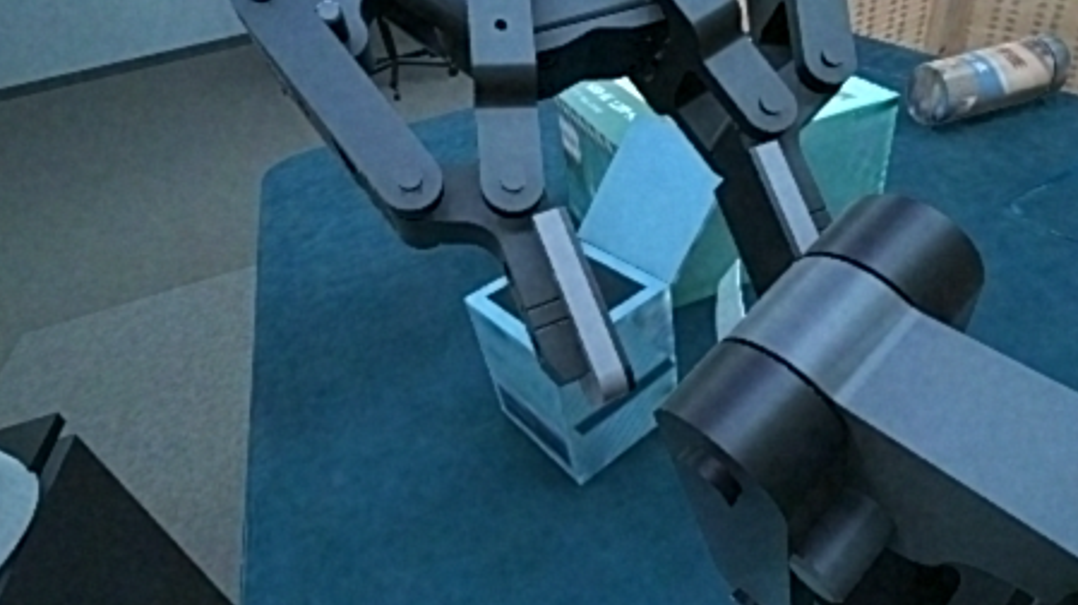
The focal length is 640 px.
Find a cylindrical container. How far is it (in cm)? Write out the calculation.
Pixel: (997, 87)
Edge pixels: (973, 52), (987, 110)
Size in pixels = √((987 − 973)² + (110 − 52)²) = 60 px
Real size ≈ 4.8 cm
Depth = focal length × real size / size in pixels = 640 × 4.8 / 60 = 51.2 cm
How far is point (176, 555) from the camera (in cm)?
46.0
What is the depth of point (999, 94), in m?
0.530
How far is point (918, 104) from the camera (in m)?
0.554
